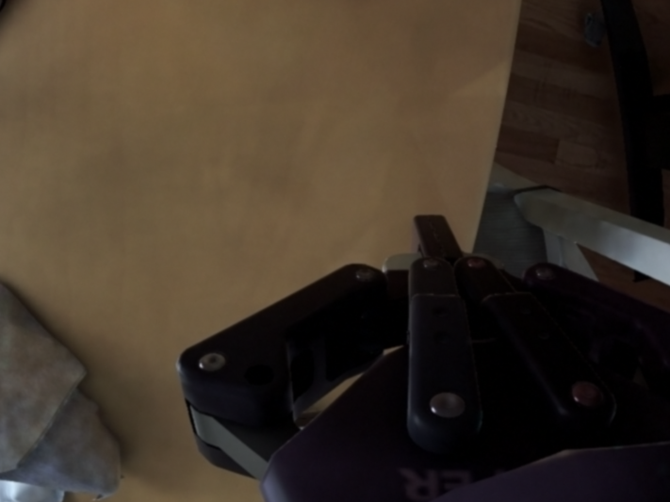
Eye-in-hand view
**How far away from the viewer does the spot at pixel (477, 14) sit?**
Roughly 24.2 centimeters.

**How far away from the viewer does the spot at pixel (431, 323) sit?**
Roughly 9.3 centimeters.

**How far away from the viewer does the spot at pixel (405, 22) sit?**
Roughly 24.8 centimeters.

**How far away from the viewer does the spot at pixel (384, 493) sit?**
Roughly 6.4 centimeters.

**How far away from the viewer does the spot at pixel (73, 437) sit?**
Roughly 30.9 centimeters.

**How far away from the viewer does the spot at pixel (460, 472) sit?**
Roughly 6.7 centimeters.

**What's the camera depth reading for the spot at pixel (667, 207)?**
95.8 centimeters or so.

